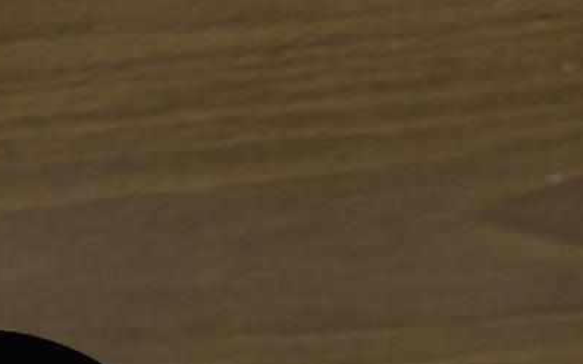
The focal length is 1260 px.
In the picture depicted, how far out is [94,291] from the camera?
0.995 feet

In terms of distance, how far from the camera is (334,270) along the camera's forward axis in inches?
11.78

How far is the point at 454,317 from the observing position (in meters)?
0.294

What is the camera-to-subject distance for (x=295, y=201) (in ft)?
0.995

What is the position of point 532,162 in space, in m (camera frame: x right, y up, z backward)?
(0.058, 0.005, -0.300)

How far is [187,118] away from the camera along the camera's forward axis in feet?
1.016

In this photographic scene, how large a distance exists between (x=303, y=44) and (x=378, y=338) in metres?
0.074

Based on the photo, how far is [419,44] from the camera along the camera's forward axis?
0.308 meters

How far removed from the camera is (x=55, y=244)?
30.6 cm

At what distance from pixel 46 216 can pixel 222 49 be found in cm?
5.9

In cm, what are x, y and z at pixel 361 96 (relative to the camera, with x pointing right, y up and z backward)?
(1.7, 2.1, -30.7)

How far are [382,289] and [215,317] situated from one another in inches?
1.58

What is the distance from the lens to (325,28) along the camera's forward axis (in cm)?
31.1

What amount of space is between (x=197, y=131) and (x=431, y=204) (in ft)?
0.194

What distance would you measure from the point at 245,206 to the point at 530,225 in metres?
0.068

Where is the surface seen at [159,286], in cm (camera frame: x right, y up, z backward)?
(-3.1, -2.5, -30.2)

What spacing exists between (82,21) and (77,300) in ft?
0.226

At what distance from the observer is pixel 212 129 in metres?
0.308
